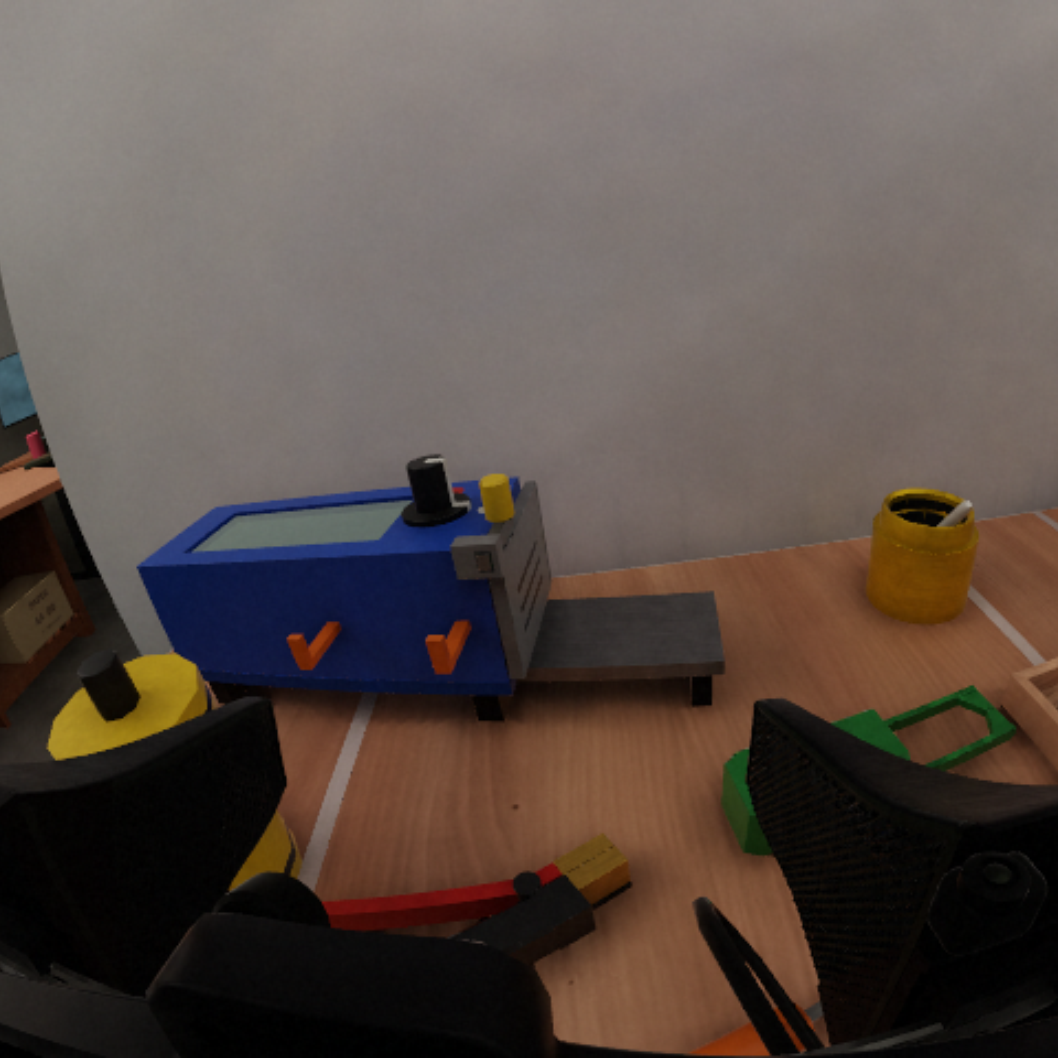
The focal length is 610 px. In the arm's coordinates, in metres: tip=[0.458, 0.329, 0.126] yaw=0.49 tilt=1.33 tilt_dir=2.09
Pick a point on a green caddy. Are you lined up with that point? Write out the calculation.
Green caddy: at (869, 732)
Where the gripper would land if lowered straight down: (588, 1015)
Error right in the image ≈ 0.137 m
Error up in the image ≈ 0.098 m
Image right, in the arm's axes = (cos(yaw), sin(yaw)) = (cos(0.49), sin(0.49)) = (0.882, 0.471)
Image up, in the arm's axes = (-sin(yaw), cos(yaw)) = (-0.471, 0.882)
Move = error right × image right + error up × image up = 0.137 × (0.882, 0.471) + 0.098 × (-0.471, 0.882) = (0.075, 0.151) m
New position = tip + move = (0.458, 0.329) + (0.075, 0.151) = (0.533, 0.480) m
Length of the move = √(0.075² + 0.151²) = 0.169 m
Lined up (within 0.02 m)? 0.169 ≥ 0.02, so no
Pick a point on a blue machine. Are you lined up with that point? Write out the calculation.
Blue machine: at (225, 594)
Where the gripper would land if lowered straight down: (588, 1015)
Error right in the image ≈ -0.203 m
Error up in the image ≈ 0.192 m
Image right, in the arm's axes = (cos(yaw), sin(yaw)) = (cos(0.49), sin(0.49)) = (0.882, 0.471)
Image up, in the arm's axes = (-sin(yaw), cos(yaw)) = (-0.471, 0.882)
Move = error right × image right + error up × image up = -0.203 × (0.882, 0.471) + 0.192 × (-0.471, 0.882) = (-0.269, 0.074) m
New position = tip + move = (0.458, 0.329) + (-0.269, 0.074) = (0.189, 0.403) m
Length of the move = √((-0.269)² + 0.074²) = 0.279 m
Lined up (within 0.02 m)? 0.279 ≥ 0.02, so no
